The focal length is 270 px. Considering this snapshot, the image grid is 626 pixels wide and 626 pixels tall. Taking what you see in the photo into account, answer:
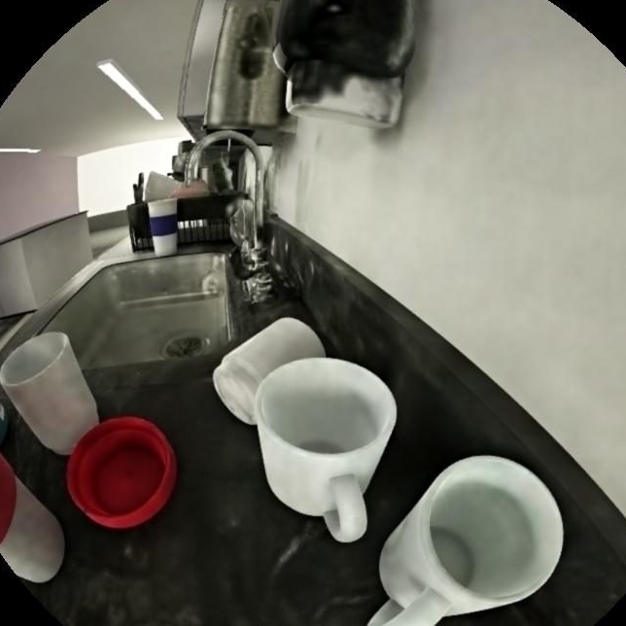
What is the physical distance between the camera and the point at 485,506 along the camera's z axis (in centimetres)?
10.9

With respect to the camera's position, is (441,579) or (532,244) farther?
(532,244)

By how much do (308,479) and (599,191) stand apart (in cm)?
20.6

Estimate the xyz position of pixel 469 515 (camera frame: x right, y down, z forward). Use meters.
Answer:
(0.097, 0.126, 0.117)

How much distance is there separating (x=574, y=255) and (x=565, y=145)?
6.0 centimetres

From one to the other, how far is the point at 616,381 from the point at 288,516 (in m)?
0.21

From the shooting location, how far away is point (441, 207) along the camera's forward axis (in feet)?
0.60

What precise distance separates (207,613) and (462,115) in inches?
14.47

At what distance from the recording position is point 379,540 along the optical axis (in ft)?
0.44

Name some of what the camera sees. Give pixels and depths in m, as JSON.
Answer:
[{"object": "small red lid", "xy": [125, 457], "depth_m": 0.171}, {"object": "tap handle", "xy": [240, 273], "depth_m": 0.380}, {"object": "white mug", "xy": [434, 553], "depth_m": 0.065}, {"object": "tap spout", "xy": [240, 138], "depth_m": 0.414}, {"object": "travel cup", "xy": [165, 234], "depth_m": 0.682}]

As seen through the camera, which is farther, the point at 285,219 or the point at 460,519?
the point at 285,219

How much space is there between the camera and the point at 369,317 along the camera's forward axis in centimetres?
25.7

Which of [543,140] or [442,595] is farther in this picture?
[543,140]

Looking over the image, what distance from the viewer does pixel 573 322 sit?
0.09 metres

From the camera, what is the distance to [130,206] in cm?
68.6

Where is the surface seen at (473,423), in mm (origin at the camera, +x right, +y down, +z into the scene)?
(98, 67, 137)

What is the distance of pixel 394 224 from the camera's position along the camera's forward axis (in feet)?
0.80

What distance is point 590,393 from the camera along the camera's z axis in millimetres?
82
